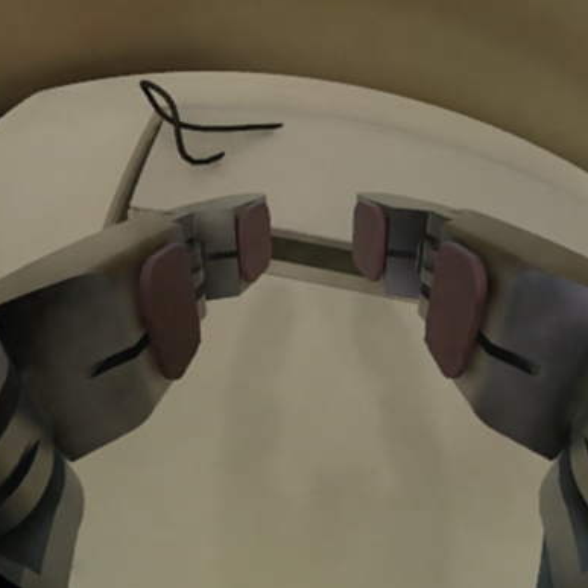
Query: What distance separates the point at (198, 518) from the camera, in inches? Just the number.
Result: 7.1
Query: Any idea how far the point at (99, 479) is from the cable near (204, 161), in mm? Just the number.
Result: 256
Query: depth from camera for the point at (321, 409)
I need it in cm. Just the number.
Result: 19.6
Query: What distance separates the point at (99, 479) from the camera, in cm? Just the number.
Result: 18.6
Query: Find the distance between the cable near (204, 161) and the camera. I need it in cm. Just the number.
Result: 20.7
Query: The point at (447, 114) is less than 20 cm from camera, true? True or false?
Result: False.
